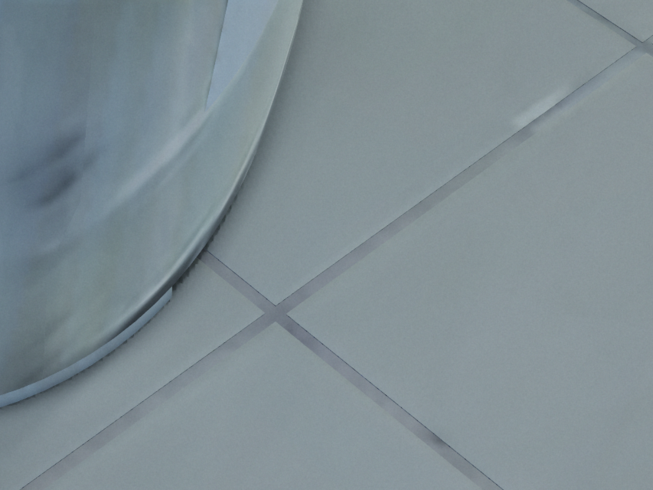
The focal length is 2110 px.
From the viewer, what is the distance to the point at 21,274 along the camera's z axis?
340 mm

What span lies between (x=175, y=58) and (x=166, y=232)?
0.050 metres

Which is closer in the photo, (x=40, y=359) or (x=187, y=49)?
(x=187, y=49)

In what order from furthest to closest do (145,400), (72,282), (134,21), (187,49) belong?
(145,400)
(72,282)
(187,49)
(134,21)

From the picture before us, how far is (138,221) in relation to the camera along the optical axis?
353mm

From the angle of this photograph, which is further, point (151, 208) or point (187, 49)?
point (151, 208)

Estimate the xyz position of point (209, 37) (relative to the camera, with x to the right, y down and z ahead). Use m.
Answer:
(-0.018, -0.033, 0.332)

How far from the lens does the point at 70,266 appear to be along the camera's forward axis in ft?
1.135

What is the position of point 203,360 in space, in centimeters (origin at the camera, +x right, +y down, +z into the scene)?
(-2.2, 2.1, 38.1)

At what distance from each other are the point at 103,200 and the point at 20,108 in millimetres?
35

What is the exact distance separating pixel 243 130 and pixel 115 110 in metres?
0.067

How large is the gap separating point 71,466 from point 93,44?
0.297 feet

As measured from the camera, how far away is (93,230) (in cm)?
34.2

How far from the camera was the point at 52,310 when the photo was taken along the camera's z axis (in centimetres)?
35.3

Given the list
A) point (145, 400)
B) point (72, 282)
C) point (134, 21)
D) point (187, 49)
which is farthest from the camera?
point (145, 400)

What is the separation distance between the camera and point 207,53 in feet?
1.100

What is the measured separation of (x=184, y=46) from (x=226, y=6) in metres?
0.013

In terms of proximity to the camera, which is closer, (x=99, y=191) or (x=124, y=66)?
(x=124, y=66)

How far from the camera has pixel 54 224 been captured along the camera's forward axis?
1.095 ft

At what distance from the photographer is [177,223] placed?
369 mm

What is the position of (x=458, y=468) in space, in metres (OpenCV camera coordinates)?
(0.023, 0.039, 0.369)

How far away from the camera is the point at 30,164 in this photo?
1.043 ft

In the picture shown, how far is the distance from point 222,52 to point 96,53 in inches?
1.56
